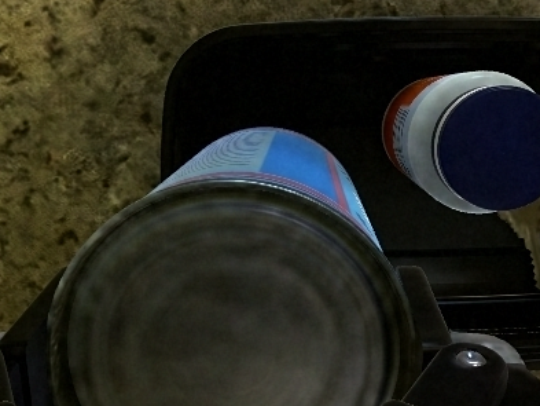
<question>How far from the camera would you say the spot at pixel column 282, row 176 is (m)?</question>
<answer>It's roughly 0.125 meters from the lens.</answer>
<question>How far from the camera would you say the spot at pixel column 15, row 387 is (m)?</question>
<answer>It's roughly 0.111 meters from the lens.</answer>
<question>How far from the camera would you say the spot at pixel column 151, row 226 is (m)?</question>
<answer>It's roughly 0.117 meters from the lens.</answer>
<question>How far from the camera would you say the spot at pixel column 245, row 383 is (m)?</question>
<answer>It's roughly 0.124 meters from the lens.</answer>
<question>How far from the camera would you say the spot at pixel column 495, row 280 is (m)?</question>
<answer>It's roughly 0.295 meters from the lens.</answer>
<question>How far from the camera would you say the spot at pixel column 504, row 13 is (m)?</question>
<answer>It's roughly 0.273 meters from the lens.</answer>
